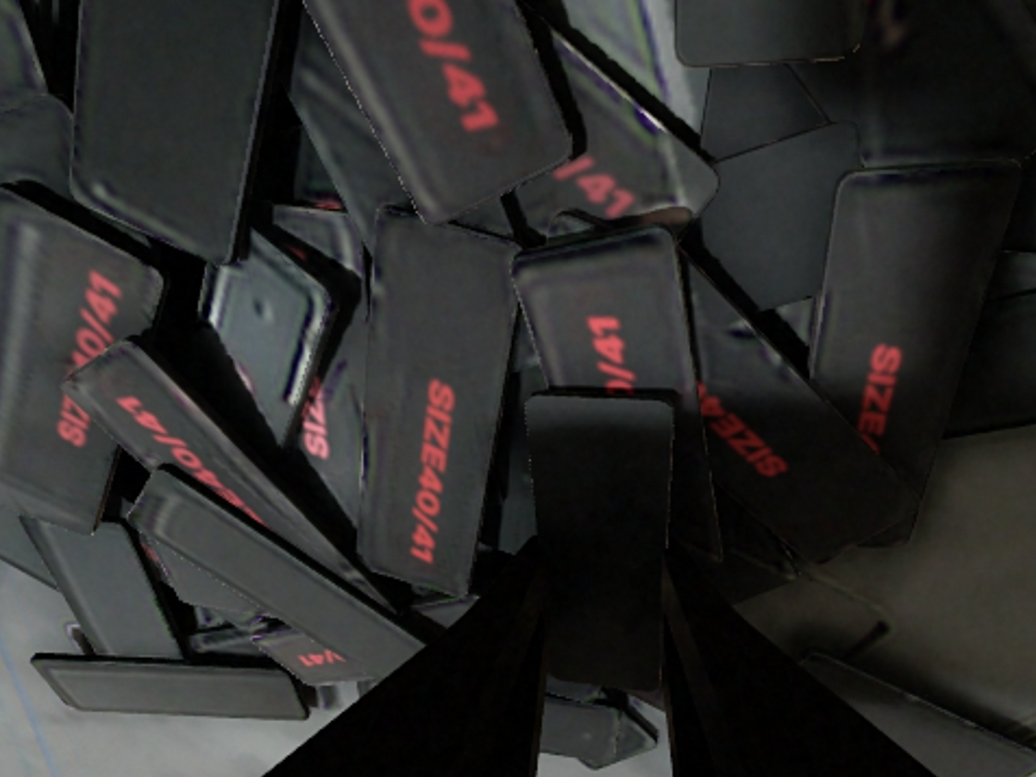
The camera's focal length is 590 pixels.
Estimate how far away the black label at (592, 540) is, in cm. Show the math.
True size ≈ 2.3 cm
Edge pixels: (537, 538), (667, 544)
Size in the image = √((667 − 537)² + (544 − 538)²) = 130 px
Distance from the camera = focal length × true size / size in the image = 590 × 2.3 / 130 = 10.4 cm
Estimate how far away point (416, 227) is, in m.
0.084
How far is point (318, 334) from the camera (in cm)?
9.1
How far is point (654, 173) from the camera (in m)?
0.082
